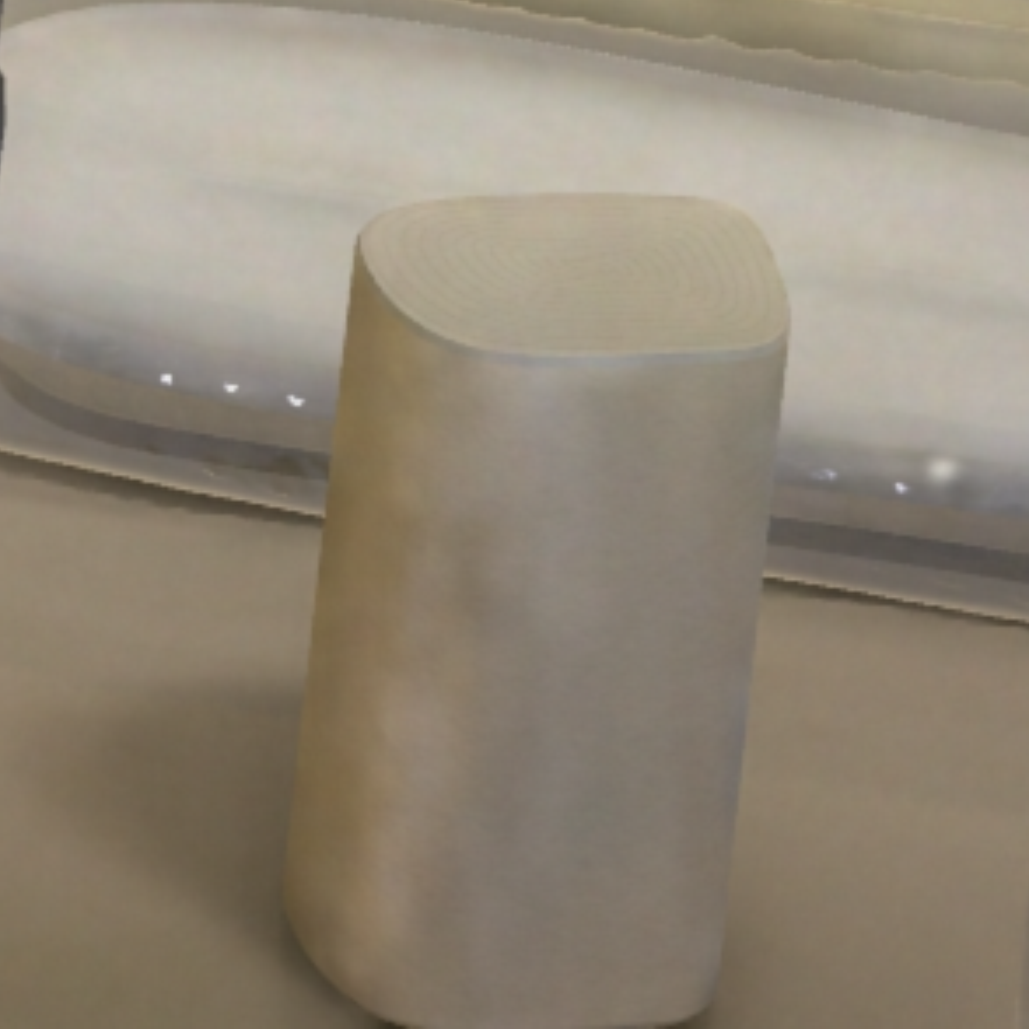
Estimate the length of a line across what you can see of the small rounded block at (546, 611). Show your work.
True size ≈ 5.8 cm
Endpoints: (315, 586), (755, 634)
Size in the image = √((755 - 315)² + (634 - 586)²) = 443 px
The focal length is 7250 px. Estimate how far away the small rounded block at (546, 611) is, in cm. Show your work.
Distance from the camera = focal length × true size / size in the image = 7250 × 5.8 / 443 = 94.9 cm
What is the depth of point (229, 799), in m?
0.987
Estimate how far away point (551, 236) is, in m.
0.917
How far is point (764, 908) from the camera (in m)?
0.966
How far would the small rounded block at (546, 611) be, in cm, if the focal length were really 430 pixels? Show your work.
Distance from the camera = focal length × true size / size in the image = 430 × 5.8 / 443 = 5.6 cm
